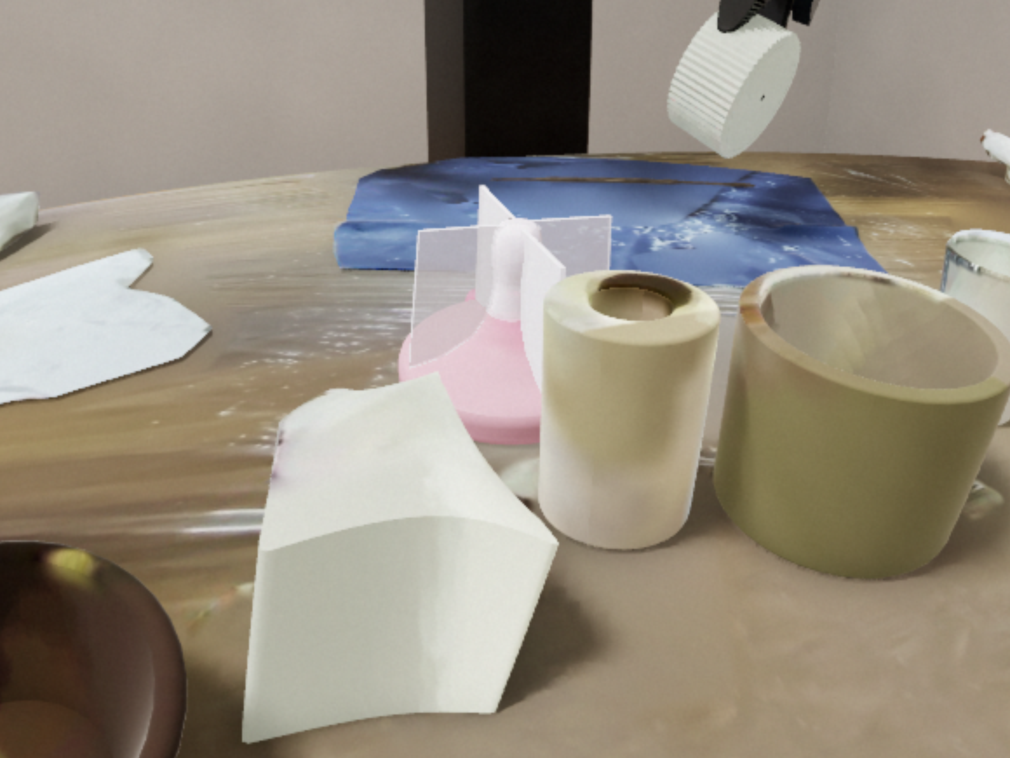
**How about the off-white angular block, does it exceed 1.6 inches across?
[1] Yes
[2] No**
[1] Yes

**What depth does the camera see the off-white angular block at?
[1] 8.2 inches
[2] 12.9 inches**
[1] 8.2 inches

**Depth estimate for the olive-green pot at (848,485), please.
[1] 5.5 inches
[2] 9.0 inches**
[2] 9.0 inches

